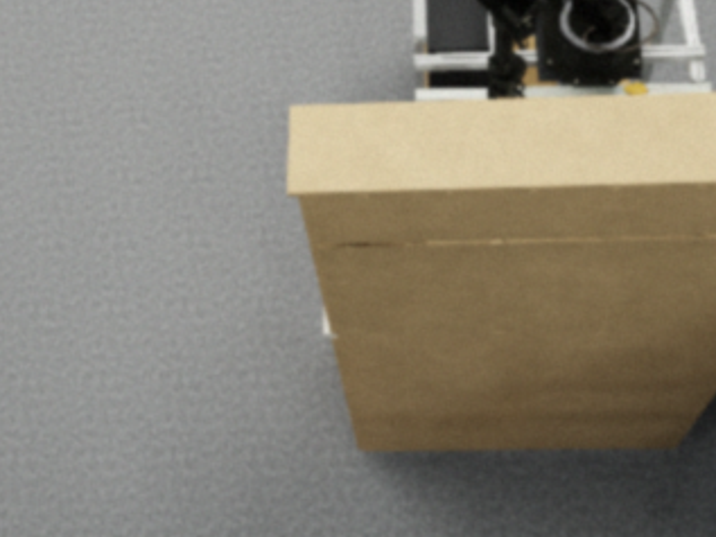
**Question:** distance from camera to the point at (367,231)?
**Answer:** Approximately 4.2 ft.

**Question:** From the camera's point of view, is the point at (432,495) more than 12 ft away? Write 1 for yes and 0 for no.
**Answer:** 0

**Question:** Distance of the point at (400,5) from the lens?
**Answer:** Depth: 8.6 ft.

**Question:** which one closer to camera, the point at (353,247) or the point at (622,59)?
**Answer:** The point at (353,247), it seems.

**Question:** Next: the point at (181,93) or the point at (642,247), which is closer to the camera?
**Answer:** The point at (642,247) is the nearer one.

